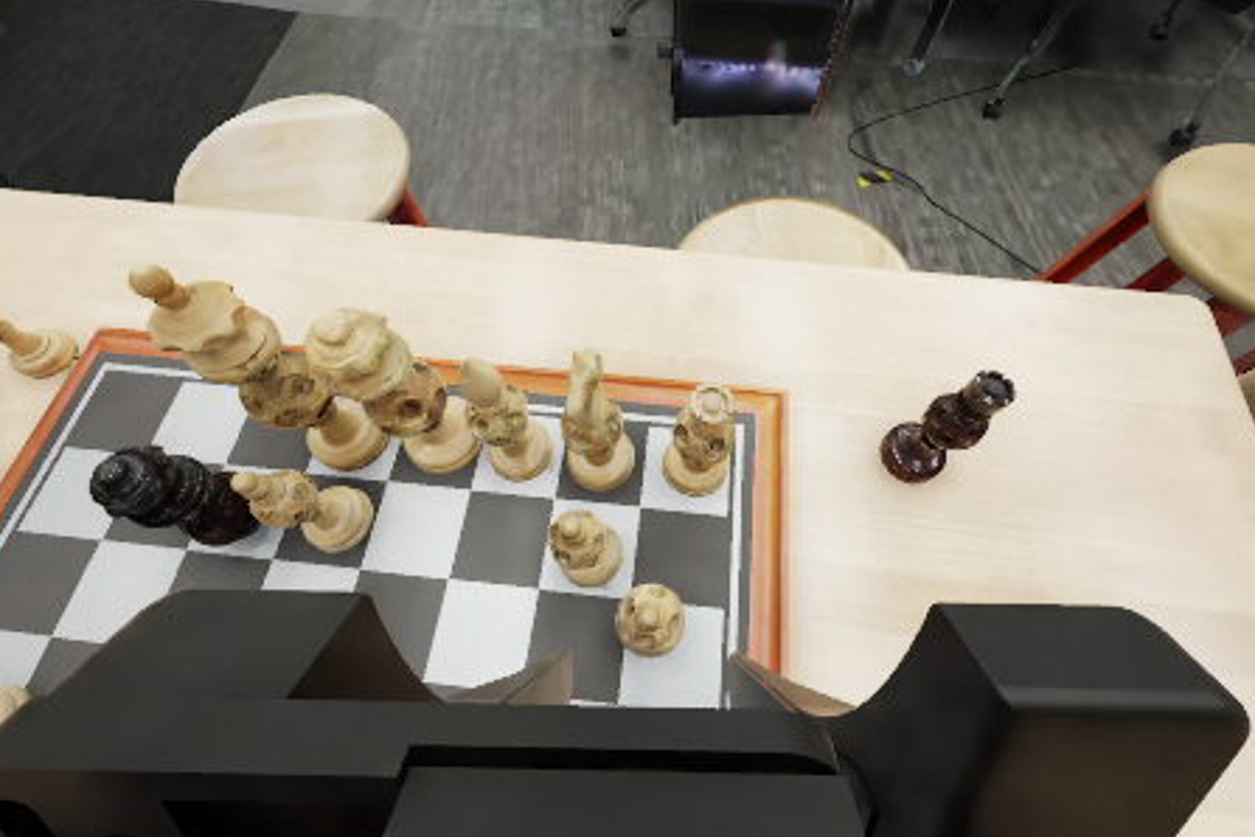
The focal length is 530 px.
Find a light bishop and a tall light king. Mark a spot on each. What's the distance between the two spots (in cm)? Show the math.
Light bishop: pixel (509, 433), depth: about 20.6 cm
Tall light king: pixel (226, 330), depth: about 16.3 cm
Difference in the image plane: about 8.3 cm
Depth difference = 20.6 - 16.3 = 4.3 cm
Straight-line distance = sqrt(difference in the image plane^2 + depth difference^2) = sqrt(8.3^2 + 4.3^2) = 9.3 cm
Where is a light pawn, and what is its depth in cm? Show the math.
Pixel: (641, 622)
Edge pixels: (615, 620), (684, 620)
Apparent size = 684 - 615 = 69 px
Actual size: about 2.3 cm
Distance from the camera = focal length * actual size / apparent size = 530 * 2.3 / 69 = 17.7 cm
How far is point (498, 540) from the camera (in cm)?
23.8
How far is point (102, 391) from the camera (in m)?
0.269
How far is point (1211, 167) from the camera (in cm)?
79.1
